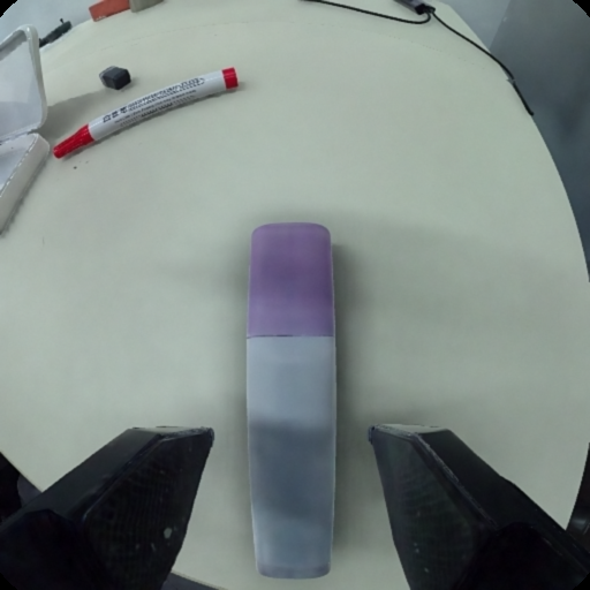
Getting the TCP in line with the whiteboard marker at (x=163, y=95) takes 8 cm left and 16 cm up.
Expressed in the hand's own frame, the displacement to the small black block at (x=110, y=80) is 14 cm left, 21 cm up and 7 cm forward.
Measured at the fingertips, my distance to pixel (x=1, y=314) is 17 cm.
Relative to where the gripper currently aims, pixel (x=154, y=312) lies 5 cm left and 3 cm up.
Counting only the direction the gripper points, the whiteboard marker at (x=163, y=95) is ahead of the jaw tips by 6 cm.
In the pointing direction, the distance still to close between the jaws and pixel (x=339, y=410) is 2 cm.
